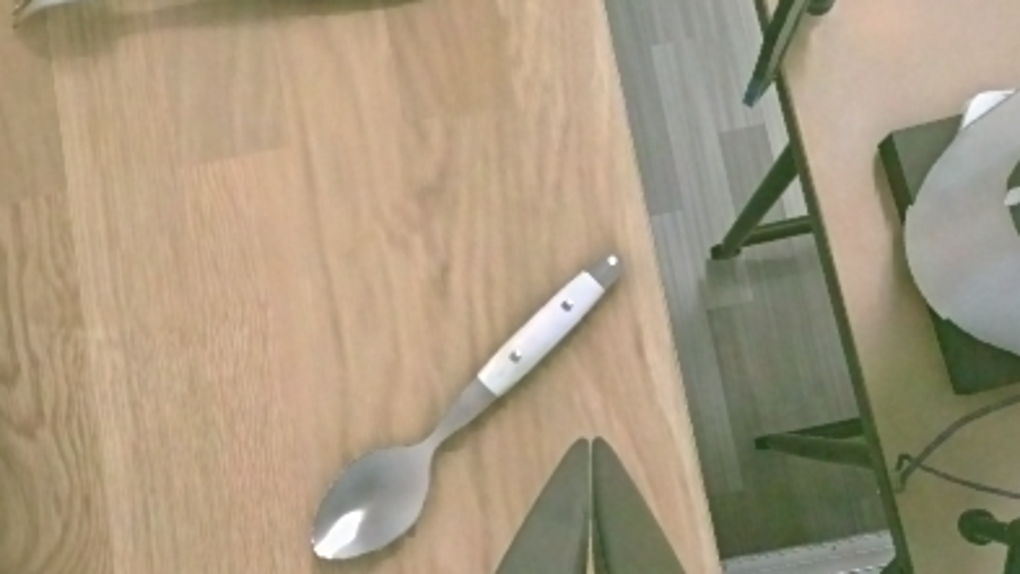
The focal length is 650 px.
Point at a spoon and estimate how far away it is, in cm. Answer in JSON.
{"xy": [388, 497], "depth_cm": 26.9}
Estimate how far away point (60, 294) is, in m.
0.282
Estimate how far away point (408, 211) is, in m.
0.281
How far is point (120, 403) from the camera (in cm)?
27.7
